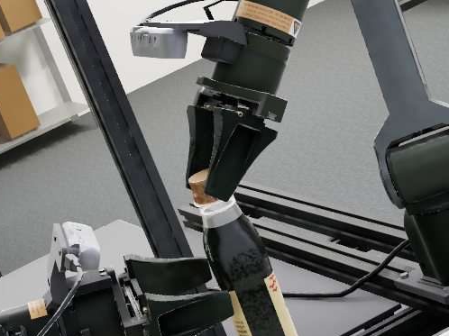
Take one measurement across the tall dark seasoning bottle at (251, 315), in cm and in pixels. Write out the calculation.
True size ≈ 4.8 cm
Edge pixels: (233, 323), (285, 303)
Size in pixels = √((285 - 233)² + (323 - 303)²) = 56 px
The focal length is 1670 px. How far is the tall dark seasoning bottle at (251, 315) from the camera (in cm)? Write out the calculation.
Depth = focal length × true size / size in pixels = 1670 × 4.8 / 56 = 143.1 cm
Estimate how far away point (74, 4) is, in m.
1.595
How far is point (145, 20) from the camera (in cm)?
149.0
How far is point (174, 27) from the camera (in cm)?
137.5
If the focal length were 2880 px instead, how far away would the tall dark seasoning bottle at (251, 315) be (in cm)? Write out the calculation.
Depth = focal length × true size / size in pixels = 2880 × 4.8 / 56 = 246.9 cm
